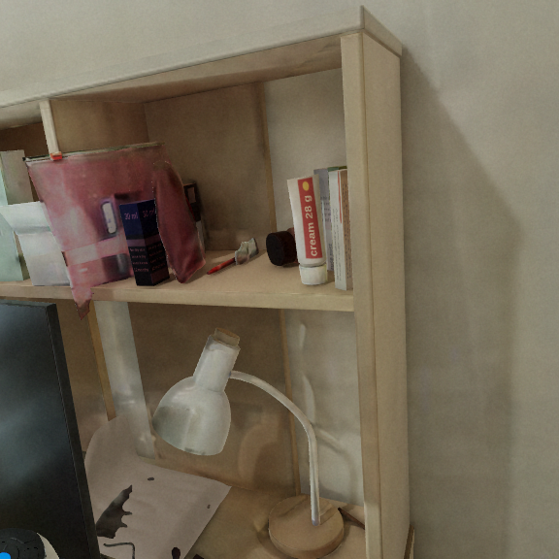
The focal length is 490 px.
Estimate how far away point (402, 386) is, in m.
0.719
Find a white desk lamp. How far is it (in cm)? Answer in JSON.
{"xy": [311, 536], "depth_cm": 78.8}
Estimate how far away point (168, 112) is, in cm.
78.7
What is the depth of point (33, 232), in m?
0.693
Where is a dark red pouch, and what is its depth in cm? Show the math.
Location: (174, 238)
Opposite edges: (155, 162), (192, 274)
Size in pixels = sqrt((192 - 155)^2 + (274 - 162)^2) = 118 px
True size ≈ 15.3 cm
Depth = focal length * true size / size in pixels = 490 * 15.3 / 118 = 63.5 cm
